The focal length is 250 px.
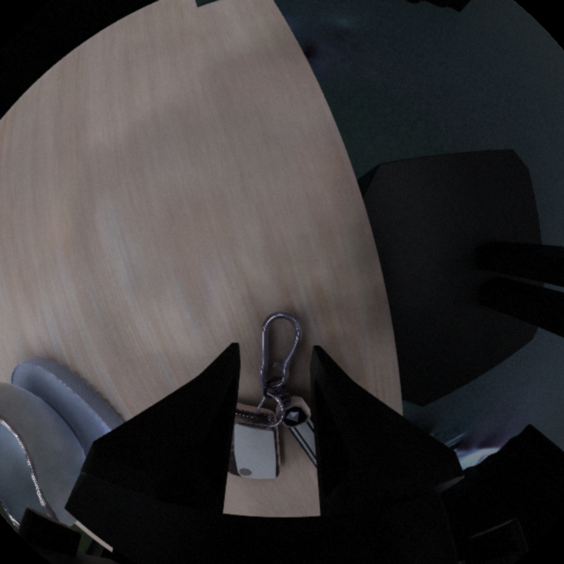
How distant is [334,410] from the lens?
0.07 metres

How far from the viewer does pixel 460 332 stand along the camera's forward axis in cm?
50.5

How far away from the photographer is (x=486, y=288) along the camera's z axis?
1.510 feet

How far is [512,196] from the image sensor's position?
0.45m

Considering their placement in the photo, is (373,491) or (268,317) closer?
(373,491)

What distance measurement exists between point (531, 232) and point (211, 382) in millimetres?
867

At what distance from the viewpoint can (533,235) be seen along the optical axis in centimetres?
46.7

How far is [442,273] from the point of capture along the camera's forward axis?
0.48 metres

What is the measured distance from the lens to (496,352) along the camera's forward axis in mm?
521

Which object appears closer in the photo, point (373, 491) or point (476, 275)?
point (373, 491)

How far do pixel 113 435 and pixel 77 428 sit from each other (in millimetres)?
188

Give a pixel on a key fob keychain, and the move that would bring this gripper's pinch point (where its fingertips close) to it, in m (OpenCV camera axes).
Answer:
(260, 434), offset (-0.010, 0.058, 0.022)

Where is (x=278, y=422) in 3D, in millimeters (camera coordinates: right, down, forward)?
(-2, 81, 129)

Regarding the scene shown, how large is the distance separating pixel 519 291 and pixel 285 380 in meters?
0.56

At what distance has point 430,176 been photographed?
0.45 m

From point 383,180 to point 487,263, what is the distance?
30.9 cm

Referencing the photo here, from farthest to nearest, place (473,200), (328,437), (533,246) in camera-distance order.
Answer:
(473,200)
(533,246)
(328,437)

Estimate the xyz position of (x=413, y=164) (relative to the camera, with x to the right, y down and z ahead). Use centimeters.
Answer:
(27.8, -24.8, 44.1)
